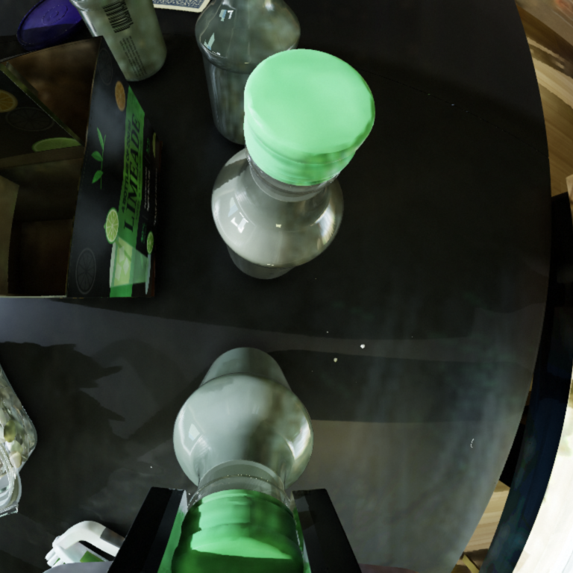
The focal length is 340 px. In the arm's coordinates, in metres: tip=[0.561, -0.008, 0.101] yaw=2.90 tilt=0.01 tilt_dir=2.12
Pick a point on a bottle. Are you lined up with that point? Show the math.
Bottle: at (267, 433)
Going straight down, the gripper lands at: (241, 496)
Error right in the image ≈ 0.008 m
Error up in the image ≈ 0.011 m
Image right, in the arm's axes = (cos(yaw), sin(yaw)) = (cos(2.90), sin(2.90)) = (-0.971, 0.239)
Image up, in the arm's axes = (-sin(yaw), cos(yaw)) = (-0.239, -0.971)
Move = error right * image right + error up * image up = 0.008 * (-0.971, 0.239) + 0.011 * (-0.239, -0.971) = (-0.010, -0.009) m
Target = tip + move = (0.561, -0.008) + (-0.010, -0.009) = (0.551, -0.017) m
Length of the move = sqrt((-0.010)^2 + (-0.009)^2) = 0.013 m
Lined up (within 0.02 m)? 0.013 < 0.02, so yes
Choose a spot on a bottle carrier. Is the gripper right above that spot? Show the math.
Bottle carrier: at (60, 146)
Going straight down, the gripper lands at: (241, 496)
Error right in the image ≈ -0.066 m
Error up in the image ≈ 0.105 m
Image right, in the arm's axes = (cos(yaw), sin(yaw)) = (cos(2.90), sin(2.90)) = (-0.971, 0.239)
Image up, in the arm's axes = (-sin(yaw), cos(yaw)) = (-0.239, -0.971)
Move = error right * image right + error up * image up = -0.066 * (-0.971, 0.239) + 0.105 * (-0.239, -0.971) = (0.039, -0.118) m
Target = tip + move = (0.561, -0.008) + (0.039, -0.118) = (0.600, -0.126) m
Length of the move = sqrt(0.039^2 + (-0.118)^2) = 0.124 m
Lined up (within 0.02 m)? 0.124 >= 0.02, so no
